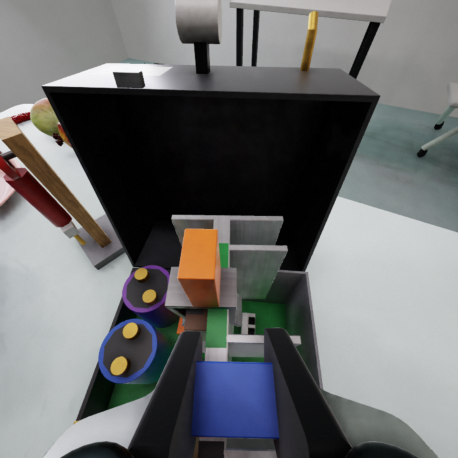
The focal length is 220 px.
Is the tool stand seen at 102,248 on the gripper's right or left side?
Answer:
left
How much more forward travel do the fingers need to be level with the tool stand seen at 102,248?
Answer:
That'd be 0.230 metres.
